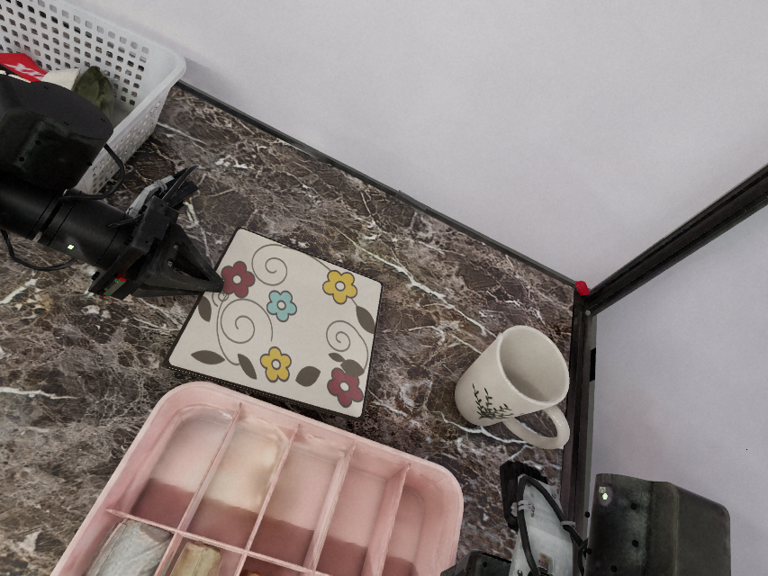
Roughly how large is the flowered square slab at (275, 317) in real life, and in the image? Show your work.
True size: about 20.4 cm
Edge pixels: (198, 296), (374, 345)
Size in pixels = sqrt((374 - 198)^2 + (345 - 296)^2) = 183 px
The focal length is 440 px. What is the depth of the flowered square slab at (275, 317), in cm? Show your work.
Depth = focal length * true size / size in pixels = 440 * 20.4 / 183 = 49.0 cm
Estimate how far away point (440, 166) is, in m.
0.717
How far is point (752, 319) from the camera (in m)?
0.524
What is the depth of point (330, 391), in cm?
48.8
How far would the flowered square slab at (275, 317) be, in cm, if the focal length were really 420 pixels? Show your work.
Depth = focal length * true size / size in pixels = 420 * 20.4 / 183 = 46.8 cm
